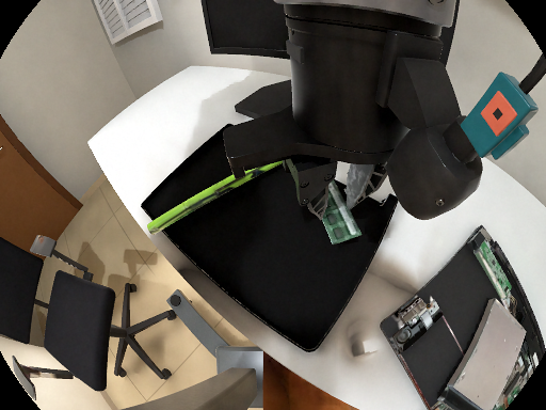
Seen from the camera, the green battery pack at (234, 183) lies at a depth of 29.9 centimeters.
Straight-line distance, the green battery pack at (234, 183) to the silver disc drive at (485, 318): 39.4 centimeters.
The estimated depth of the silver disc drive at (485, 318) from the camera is 14.0 centimeters.
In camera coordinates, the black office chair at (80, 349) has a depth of 40.5 centimeters.
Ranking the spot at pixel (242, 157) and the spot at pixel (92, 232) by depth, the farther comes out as the spot at pixel (92, 232).
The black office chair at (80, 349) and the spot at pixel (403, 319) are 93.9 centimeters apart.
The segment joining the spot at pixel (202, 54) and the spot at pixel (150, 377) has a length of 154.0 centimeters.
